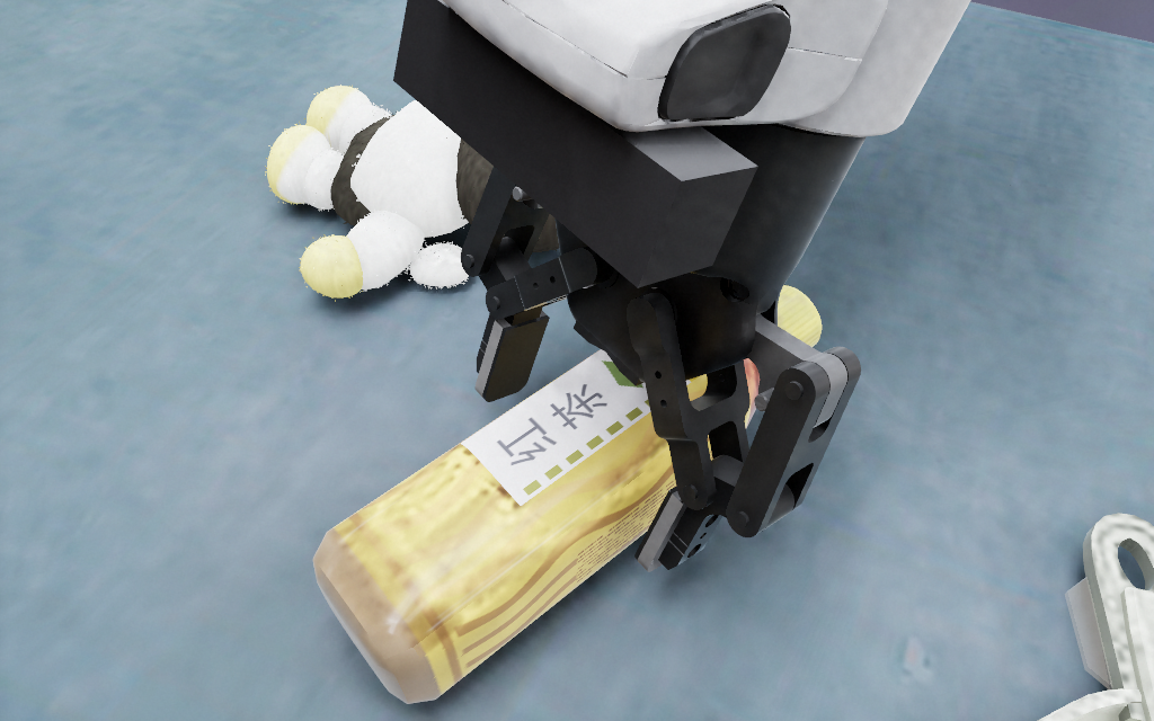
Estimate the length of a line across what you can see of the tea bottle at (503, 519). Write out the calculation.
Physical size ≈ 6.5 cm
Endpoints: (454, 446), (558, 601)
Apparent size = √((558 - 454)² + (601 - 446)²) = 187 px
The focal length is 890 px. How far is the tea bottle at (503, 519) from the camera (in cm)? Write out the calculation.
Depth = focal length × physical size / apparent size = 890 × 6.5 / 187 = 30.9 cm
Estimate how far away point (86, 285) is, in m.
0.428
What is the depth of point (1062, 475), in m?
0.366
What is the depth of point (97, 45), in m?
0.549
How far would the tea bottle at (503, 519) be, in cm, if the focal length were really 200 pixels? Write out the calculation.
Depth = focal length × physical size / apparent size = 200 × 6.5 / 187 = 7.0 cm
